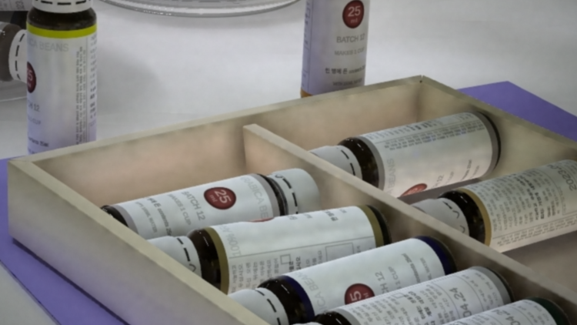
camera depth of the spot at (161, 250) (millimeters)	517
camera range to the yellow banded white vial at (53, 123) (millimeters)	616
lens-to-spot at (493, 120) distance (millimeters)	644
proximity winner the grey banded white vial at (398, 155) vs the spot at (405, 306)	spot at (405, 306)
the grey banded white vial at (398, 155)–the yellow banded white vial at (53, 123) distance (millimeters)	120
